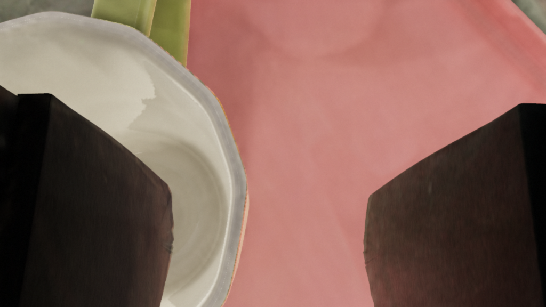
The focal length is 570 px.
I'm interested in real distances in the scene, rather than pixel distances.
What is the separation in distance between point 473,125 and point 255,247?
104mm

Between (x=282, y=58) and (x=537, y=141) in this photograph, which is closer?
(x=537, y=141)

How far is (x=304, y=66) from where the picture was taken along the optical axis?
240mm

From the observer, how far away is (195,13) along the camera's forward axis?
0.24m

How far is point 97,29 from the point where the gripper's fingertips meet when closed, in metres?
0.06

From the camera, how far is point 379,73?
0.24 meters

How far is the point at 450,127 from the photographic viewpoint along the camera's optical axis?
23.8 centimetres

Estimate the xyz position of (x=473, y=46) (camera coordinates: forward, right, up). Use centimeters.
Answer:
(24.2, 8.5, 4.6)

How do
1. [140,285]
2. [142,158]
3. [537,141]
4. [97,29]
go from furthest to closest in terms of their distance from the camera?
1. [142,158]
2. [97,29]
3. [140,285]
4. [537,141]

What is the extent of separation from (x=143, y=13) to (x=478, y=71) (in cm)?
15.6

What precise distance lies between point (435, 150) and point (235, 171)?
139 mm

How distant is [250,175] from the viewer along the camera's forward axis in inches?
9.22

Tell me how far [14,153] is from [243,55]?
20.0 cm

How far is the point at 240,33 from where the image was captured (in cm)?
24.2

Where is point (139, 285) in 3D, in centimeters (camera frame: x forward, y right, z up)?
(8.1, -1.9, -1.9)

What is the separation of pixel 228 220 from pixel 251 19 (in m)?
0.14

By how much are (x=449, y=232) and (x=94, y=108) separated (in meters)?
0.15

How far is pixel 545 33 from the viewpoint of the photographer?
0.809 ft

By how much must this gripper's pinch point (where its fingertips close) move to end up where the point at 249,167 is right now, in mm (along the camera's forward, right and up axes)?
(137, -9, -1)

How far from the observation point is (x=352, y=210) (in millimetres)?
233

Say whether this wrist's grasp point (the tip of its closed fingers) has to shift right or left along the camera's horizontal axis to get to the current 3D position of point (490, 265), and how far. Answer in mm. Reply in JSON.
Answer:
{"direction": "right", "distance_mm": 19}

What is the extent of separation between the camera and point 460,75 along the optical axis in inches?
9.48

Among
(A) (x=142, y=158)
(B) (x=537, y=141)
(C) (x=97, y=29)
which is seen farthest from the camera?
(A) (x=142, y=158)

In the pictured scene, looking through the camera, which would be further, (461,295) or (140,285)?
(140,285)

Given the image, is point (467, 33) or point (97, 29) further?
point (467, 33)

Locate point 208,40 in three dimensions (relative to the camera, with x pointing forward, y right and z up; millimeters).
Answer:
(241, -27, 48)

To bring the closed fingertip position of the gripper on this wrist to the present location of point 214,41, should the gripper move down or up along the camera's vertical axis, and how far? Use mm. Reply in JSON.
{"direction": "up", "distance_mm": 52}
